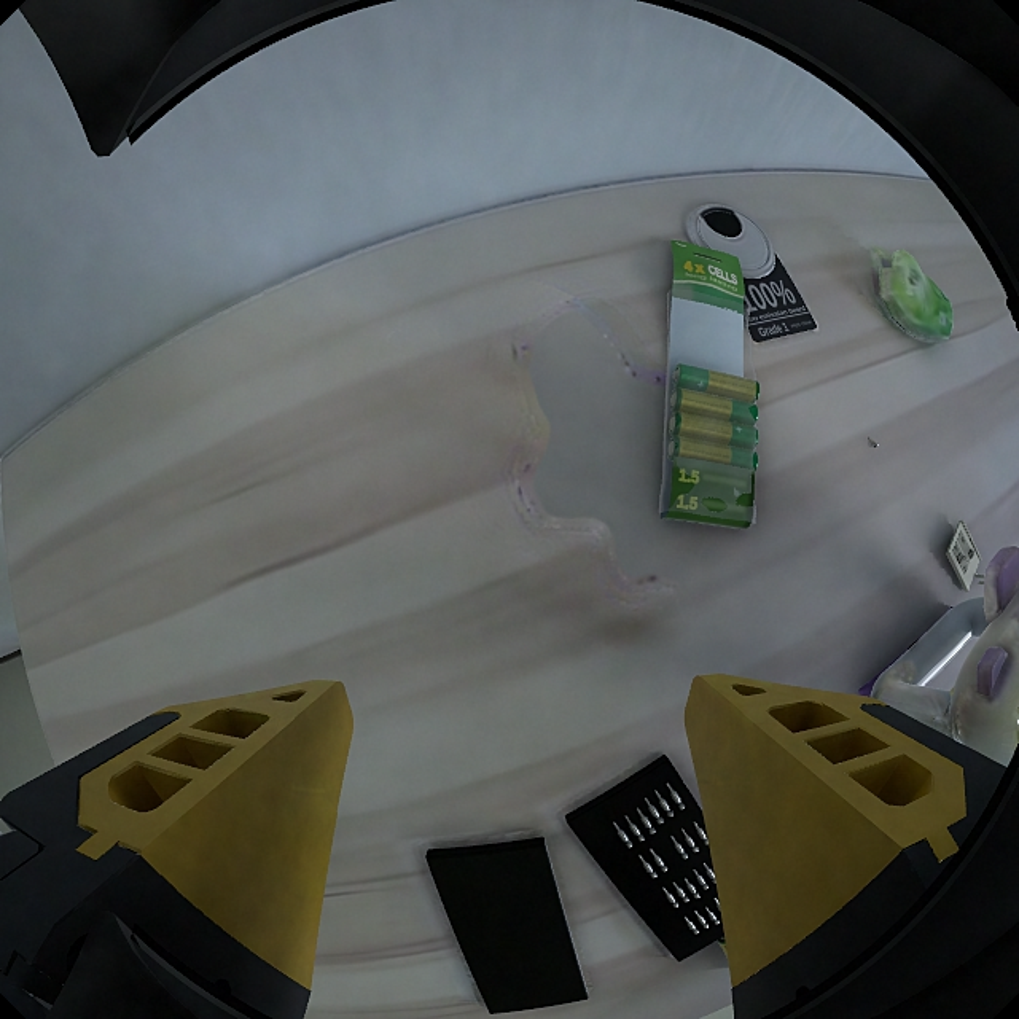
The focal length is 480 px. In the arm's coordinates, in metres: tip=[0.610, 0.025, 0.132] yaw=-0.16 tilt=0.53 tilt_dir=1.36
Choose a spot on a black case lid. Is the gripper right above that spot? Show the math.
Black case lid: at (513, 900)
Where the gripper would land: (509, 628)
Gap right in the picture ≈ -0.001 m
Gap up in the picture ≈ -0.155 m
Picture right, in the arm's axes = (cos(yaw), sin(yaw)) = (cos(-0.16), sin(-0.16)) = (0.987, -0.159)
Picture up, in the arm's axes = (-sin(yaw), cos(yaw)) = (0.159, 0.987)
Move = gap right × picture right + gap up × picture up = -0.001 × (0.987, -0.159) + (-0.155) × (0.159, 0.987) = (-0.026, -0.153) m
New position = tip + move = (0.610, 0.025) + (-0.026, -0.153) = (0.584, -0.128) m
Distance to move = √((-0.026)² + (-0.153)²) = 0.155 m
Lined up (within 0.02 m)? 0.155 ≥ 0.02, so no
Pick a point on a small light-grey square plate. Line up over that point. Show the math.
Small light-grey square plate: at (962, 551)
Where the gripper would land: (509, 628)
Gap right in the picture ≈ 0.320 m
Gap up in the picture ≈ 0.023 m
Picture right, in the arm's axes = (cos(yaw), sin(yaw)) = (cos(-0.16), sin(-0.16)) = (0.987, -0.159)
Picture up, in the arm's axes = (-sin(yaw), cos(yaw)) = (0.159, 0.987)
Move = gap right × picture right + gap up × picture up = 0.320 × (0.987, -0.159) + 0.023 × (0.159, 0.987) = (0.319, -0.028) m
New position = tip + move = (0.610, 0.025) + (0.319, -0.028) = (0.929, -0.003) m
Distance to move = √(0.319² + (-0.028)²) = 0.320 m
Lined up already (within 0.02 m)? 0.320 ≥ 0.02, so no
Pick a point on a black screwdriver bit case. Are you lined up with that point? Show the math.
Black screwdriver bit case: at (626, 819)
Where the gripper would land: (509, 628)
Gap right in the picture ≈ 0.058 m
Gap up in the picture ≈ -0.105 m
Picture right, in the arm's axes = (cos(yaw), sin(yaw)) = (cos(-0.16), sin(-0.16)) = (0.987, -0.159)
Picture up, in the arm's axes = (-sin(yaw), cos(yaw)) = (0.159, 0.987)
Move = gap right × picture right + gap up × picture up = 0.058 × (0.987, -0.159) + (-0.105) × (0.159, 0.987) = (0.041, -0.113) m
New position = tip + move = (0.610, 0.025) + (0.041, -0.113) = (0.651, -0.088) m
Distance to move = √(0.041² + (-0.113)²) = 0.120 m
Lined up (within 0.02 m)? 0.120 ≥ 0.02, so no
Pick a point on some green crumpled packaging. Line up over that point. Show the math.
Green crumpled packaging: at (909, 303)
Where the gripper would land: (509, 628)
Gap right in the picture ≈ 0.299 m
Gap up in the picture ≈ 0.205 m
Picture right, in the arm's axes = (cos(yaw), sin(yaw)) = (cos(-0.16), sin(-0.16)) = (0.987, -0.159)
Picture up, in the arm's axes = (-sin(yaw), cos(yaw)) = (0.159, 0.987)
Move = gap right × picture right + gap up × picture up = 0.299 × (0.987, -0.159) + 0.205 × (0.159, 0.987) = (0.328, 0.155) m
New position = tip + move = (0.610, 0.025) + (0.328, 0.155) = (0.938, 0.180) m
Distance to move = √(0.328² + 0.155²) = 0.363 m
Lined up already (within 0.02 m)? 0.363 ≥ 0.02, so no
